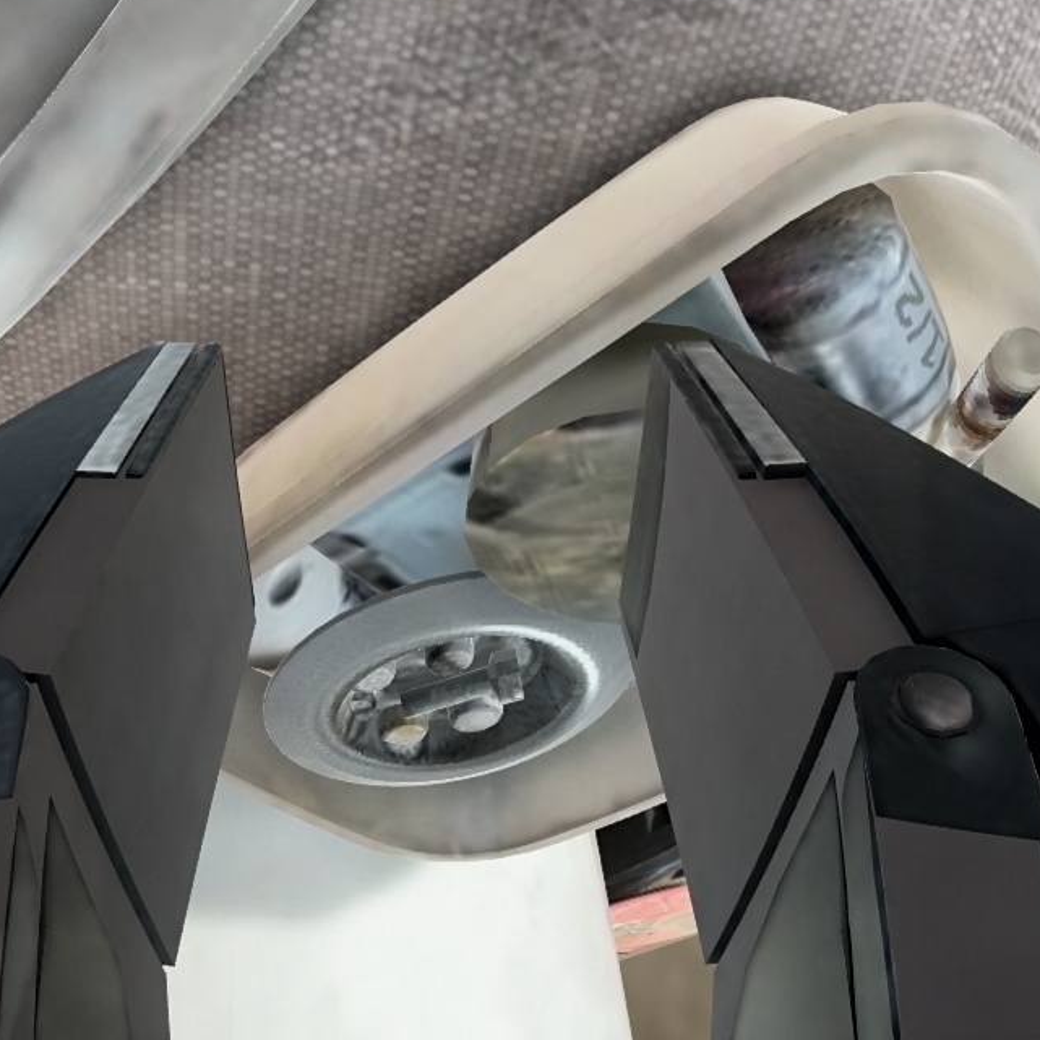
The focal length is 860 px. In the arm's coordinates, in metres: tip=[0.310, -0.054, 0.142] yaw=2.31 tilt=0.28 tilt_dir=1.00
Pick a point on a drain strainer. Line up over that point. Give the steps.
Drain strainer: at (367, 696)
Going straight down, the gripper lands at: (403, 164)
Gap right in the picture: about -0.010 m
Gap up in the picture: about -0.076 m
Picture right, in the arm's axes = (cos(yaw), sin(yaw)) = (cos(2.31), sin(2.31)) = (-0.674, 0.739)
Picture up, in the arm's axes = (-sin(yaw), cos(yaw)) = (-0.739, -0.674)
Move = gap right * picture right + gap up * picture up = -0.010 * (-0.674, 0.739) + (-0.076) * (-0.739, -0.674) = (0.063, 0.044) m
Target = tip + move = (0.310, -0.054) + (0.063, 0.044) = (0.373, -0.010) m
Length of the move = sqrt(0.063^2 + 0.044^2) = 0.077 m
Lined up before moving (within 0.02 m)? 0.077 >= 0.02, so no
